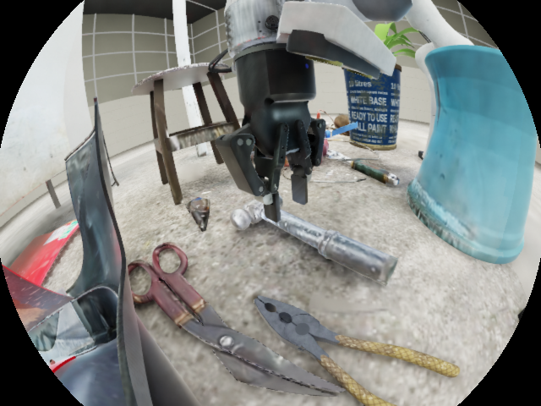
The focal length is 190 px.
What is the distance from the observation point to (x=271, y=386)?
8.6 centimetres

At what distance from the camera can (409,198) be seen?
0.862 ft

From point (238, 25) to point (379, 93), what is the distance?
0.567 m

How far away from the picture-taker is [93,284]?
110 millimetres

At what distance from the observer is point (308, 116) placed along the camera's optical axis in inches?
7.44

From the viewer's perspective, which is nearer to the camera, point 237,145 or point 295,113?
point 237,145

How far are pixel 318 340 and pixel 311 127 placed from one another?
214 mm

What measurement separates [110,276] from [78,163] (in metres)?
0.134

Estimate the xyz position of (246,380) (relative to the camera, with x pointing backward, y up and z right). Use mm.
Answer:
(-92, -124, -17)

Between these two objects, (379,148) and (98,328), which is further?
(379,148)

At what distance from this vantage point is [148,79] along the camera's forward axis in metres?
0.248

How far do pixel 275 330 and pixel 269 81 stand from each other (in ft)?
0.628

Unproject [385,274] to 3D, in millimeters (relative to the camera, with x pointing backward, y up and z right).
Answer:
(-143, -65, 104)

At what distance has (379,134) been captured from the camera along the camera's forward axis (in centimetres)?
54.8

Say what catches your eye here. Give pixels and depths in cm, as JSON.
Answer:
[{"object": "maroon handled tin snips", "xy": [254, 364], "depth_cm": 10.3}, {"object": "round stool", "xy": [199, 134], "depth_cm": 35.1}, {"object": "yellow handled pliers", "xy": [298, 329], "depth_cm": 11.9}, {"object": "silver hammer", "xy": [241, 220], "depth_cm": 24.3}, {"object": "white pole", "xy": [180, 48], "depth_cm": 46.8}, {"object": "teal container", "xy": [463, 171], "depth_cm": 15.1}]

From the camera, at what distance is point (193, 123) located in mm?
652

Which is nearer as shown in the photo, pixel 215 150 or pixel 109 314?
pixel 109 314

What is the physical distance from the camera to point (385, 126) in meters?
0.529
